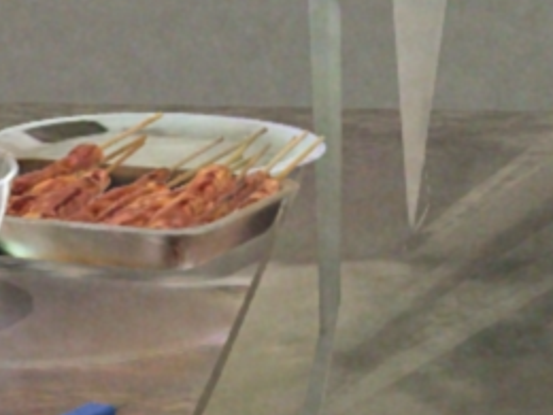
- What depth does the camera see the metal tray at (137,254) at?
- 2.26 m.
- I'm trying to figure out if point (75,135) or point (166,224) is closer to the camera. Which?
- Point (166,224).
- Determine the distance from the meat skewer at (105,201) to point (43,245).
- 0.11 m.
- What distance is point (166,262) from the camera at?
- 2.25 m.
